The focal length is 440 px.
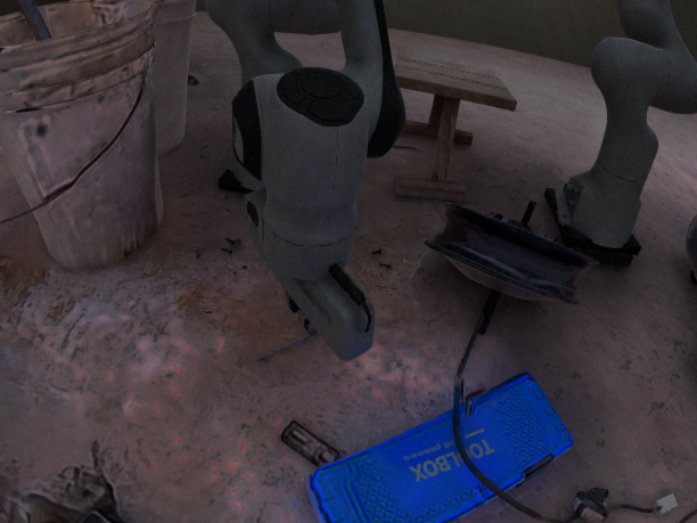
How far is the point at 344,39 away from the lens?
420 millimetres

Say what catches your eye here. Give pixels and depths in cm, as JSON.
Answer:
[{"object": "white bucket", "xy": [98, 83], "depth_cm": 45.3}, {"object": "blue tool case", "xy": [423, 482], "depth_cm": 41.3}, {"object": "wooden stool", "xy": [433, 73], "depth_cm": 87.0}]

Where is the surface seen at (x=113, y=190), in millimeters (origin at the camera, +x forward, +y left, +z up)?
(563, 339, 92)

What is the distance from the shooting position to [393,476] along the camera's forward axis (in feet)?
1.361

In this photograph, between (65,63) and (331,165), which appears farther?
(65,63)

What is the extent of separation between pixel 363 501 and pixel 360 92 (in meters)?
0.379

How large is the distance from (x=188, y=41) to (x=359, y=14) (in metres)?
0.587

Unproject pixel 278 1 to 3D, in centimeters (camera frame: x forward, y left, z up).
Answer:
(58.5, 11.5, 39.4)

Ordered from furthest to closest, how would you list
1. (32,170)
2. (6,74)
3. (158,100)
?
(158,100) > (32,170) > (6,74)

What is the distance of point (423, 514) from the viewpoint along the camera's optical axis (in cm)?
39.0

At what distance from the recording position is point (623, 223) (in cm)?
72.8

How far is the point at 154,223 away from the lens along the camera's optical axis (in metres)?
0.685

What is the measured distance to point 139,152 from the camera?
1.909ft

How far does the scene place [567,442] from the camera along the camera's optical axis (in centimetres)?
45.1

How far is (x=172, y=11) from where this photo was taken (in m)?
0.691

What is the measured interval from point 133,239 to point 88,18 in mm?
401

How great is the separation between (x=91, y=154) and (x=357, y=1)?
39.2 centimetres

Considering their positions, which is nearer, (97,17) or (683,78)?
(683,78)
